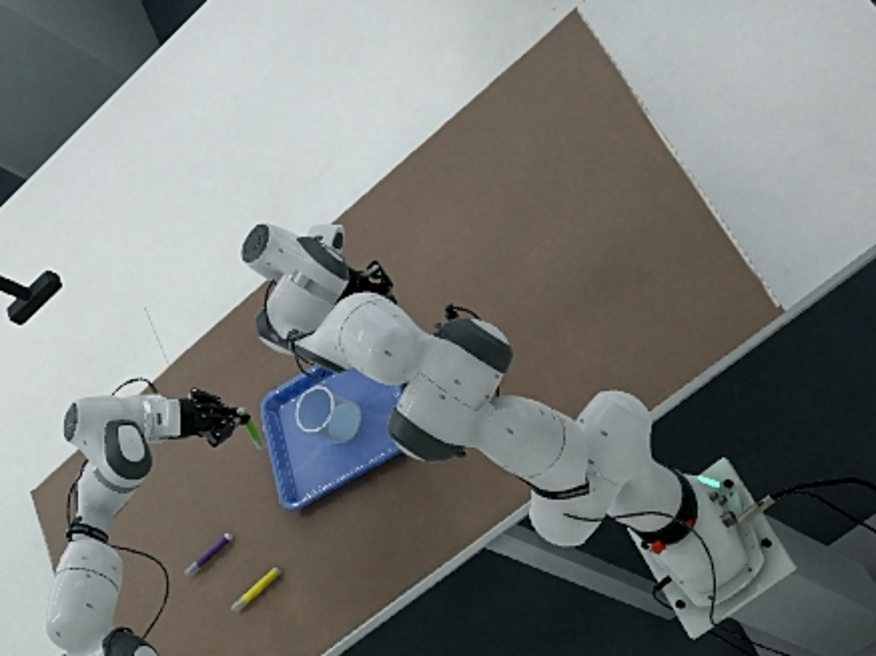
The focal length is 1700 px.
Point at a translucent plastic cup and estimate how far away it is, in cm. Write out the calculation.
Position in the image: (331, 414)
Edges: (299, 403), (360, 426)
Span in pixels = √((360 − 299)² + (426 − 403)²) = 65 px
Physical span ≈ 12.5 cm
Distance = focal length × physical span / span in pixels = 1700 × 12.5 / 65 = 326.9 cm
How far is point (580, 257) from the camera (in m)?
3.016
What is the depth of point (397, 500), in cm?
312.7
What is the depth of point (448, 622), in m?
3.886
